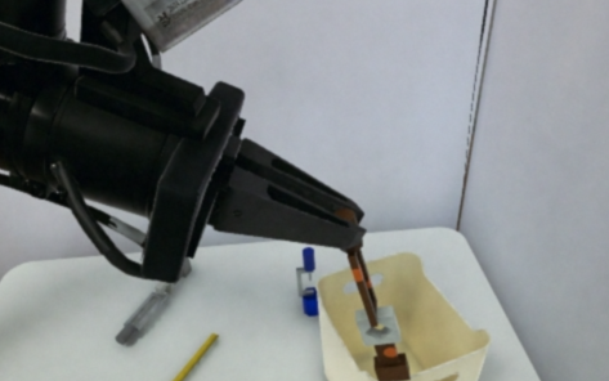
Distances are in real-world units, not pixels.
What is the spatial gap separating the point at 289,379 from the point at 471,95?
37.2 cm

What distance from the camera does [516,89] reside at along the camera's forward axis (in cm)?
48.9

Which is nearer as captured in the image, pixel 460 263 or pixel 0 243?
pixel 460 263

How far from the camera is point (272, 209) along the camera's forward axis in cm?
22.7

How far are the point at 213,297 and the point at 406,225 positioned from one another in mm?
275

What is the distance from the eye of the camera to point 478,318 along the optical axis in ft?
1.74

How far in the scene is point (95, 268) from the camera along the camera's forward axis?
0.63 m

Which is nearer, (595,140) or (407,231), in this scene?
(595,140)

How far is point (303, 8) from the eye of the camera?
0.52m

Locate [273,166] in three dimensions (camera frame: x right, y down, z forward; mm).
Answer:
(-16, -12, 256)

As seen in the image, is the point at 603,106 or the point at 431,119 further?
the point at 431,119

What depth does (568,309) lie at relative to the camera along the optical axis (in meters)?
0.42

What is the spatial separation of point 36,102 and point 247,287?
0.41 meters

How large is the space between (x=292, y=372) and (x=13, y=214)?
0.42 m

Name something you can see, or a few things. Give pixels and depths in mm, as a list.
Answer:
- brown lever (385, 339): 293 mm
- grey slotted bar (165, 294): 572 mm
- blue handled bracket (307, 297): 534 mm

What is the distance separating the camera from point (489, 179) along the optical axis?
1.858 feet

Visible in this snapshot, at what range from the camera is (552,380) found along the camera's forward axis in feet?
1.48

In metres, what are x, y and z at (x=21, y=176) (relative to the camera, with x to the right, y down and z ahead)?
(-0.129, -0.006, 0.224)
